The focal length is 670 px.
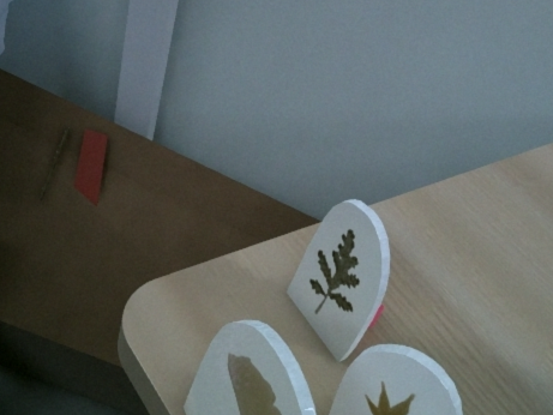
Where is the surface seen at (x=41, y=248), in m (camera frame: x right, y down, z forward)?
(-0.291, 0.051, 0.828)

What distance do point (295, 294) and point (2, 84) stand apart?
0.578 meters

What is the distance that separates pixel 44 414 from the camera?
1093mm

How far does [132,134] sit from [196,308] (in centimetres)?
48.5

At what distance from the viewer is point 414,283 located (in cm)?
44.8

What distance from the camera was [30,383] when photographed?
1124mm

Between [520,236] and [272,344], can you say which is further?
[520,236]

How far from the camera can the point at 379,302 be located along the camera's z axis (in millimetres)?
348

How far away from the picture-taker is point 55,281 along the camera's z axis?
2.718 feet

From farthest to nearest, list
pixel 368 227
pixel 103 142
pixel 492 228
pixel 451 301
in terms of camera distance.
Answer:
pixel 103 142 > pixel 492 228 > pixel 451 301 > pixel 368 227

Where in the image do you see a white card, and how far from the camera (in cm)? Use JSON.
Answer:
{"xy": [343, 288], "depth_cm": 36.4}

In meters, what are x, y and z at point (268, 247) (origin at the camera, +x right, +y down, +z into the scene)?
(-0.005, 0.026, 0.435)

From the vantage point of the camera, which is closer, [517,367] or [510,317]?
[517,367]

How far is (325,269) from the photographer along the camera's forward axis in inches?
14.69

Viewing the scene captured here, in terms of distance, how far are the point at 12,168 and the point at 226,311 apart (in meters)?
0.539

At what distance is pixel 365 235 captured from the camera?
34.0 centimetres

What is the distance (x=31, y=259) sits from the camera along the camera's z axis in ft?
2.718

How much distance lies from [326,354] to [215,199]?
47.4cm
